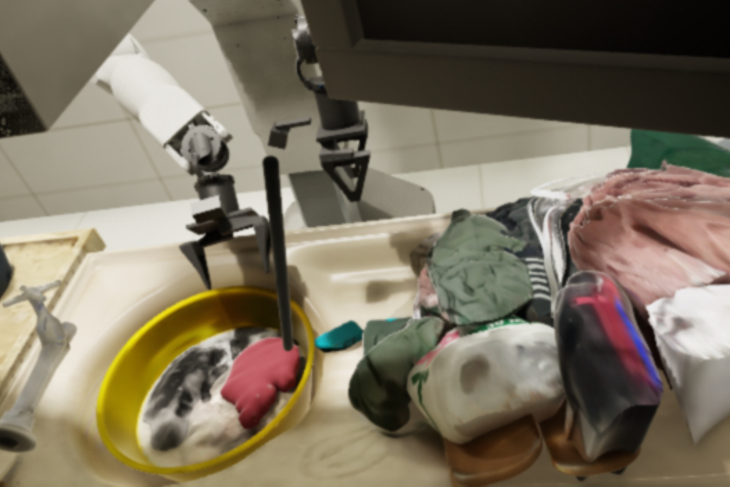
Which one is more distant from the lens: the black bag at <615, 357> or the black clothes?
the black clothes

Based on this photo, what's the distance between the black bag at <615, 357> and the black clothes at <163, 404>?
~28.4 inches

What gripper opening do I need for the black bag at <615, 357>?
~3.7 inches

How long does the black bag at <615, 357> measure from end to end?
~7.1 inches

